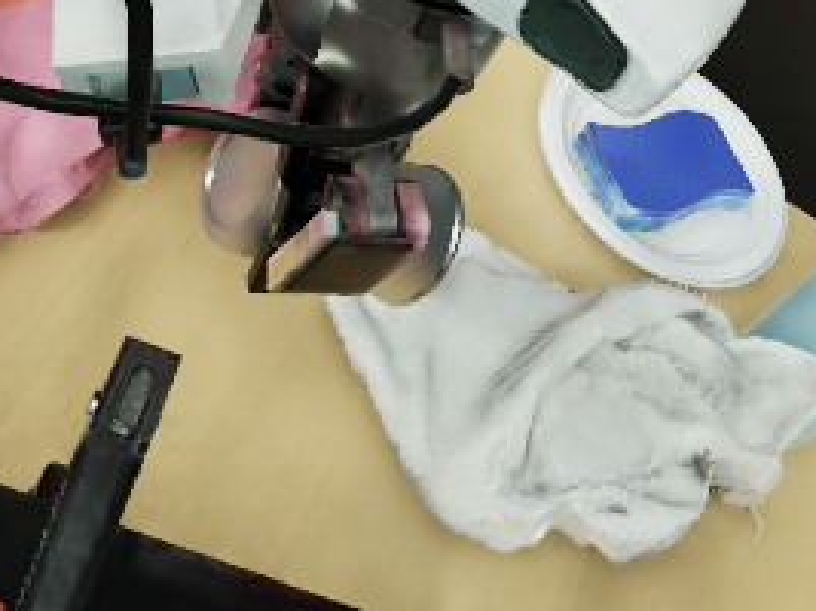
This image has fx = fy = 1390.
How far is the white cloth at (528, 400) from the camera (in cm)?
66.6
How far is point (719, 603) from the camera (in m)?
0.681
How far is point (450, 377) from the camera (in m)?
0.631
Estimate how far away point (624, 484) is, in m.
0.647
